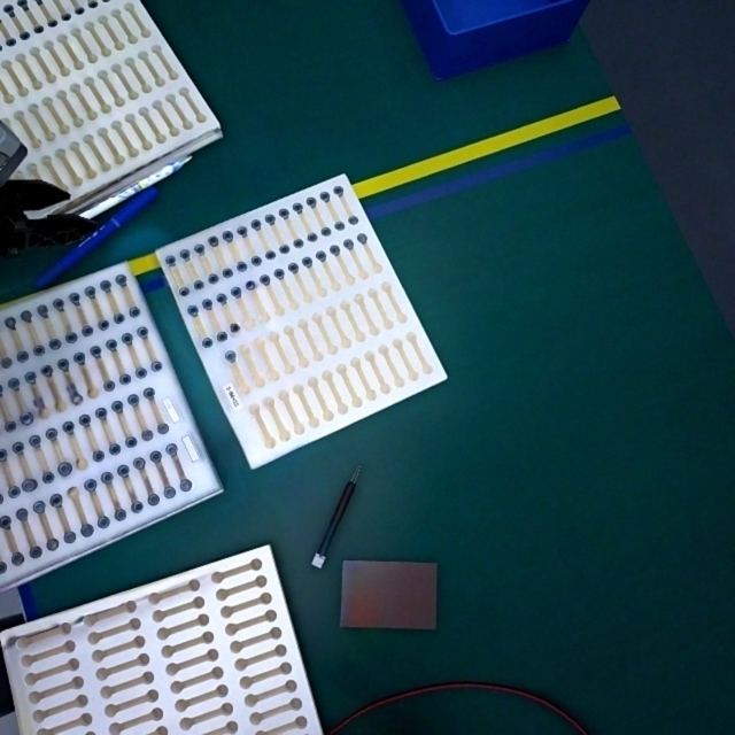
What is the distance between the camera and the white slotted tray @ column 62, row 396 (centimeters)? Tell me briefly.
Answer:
The camera is 62.4 centimeters from the white slotted tray @ column 62, row 396.
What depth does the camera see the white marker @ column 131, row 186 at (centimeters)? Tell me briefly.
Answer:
67.8 centimeters or so.
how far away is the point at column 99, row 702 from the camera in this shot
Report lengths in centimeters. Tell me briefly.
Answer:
Close to 57.9 centimeters.
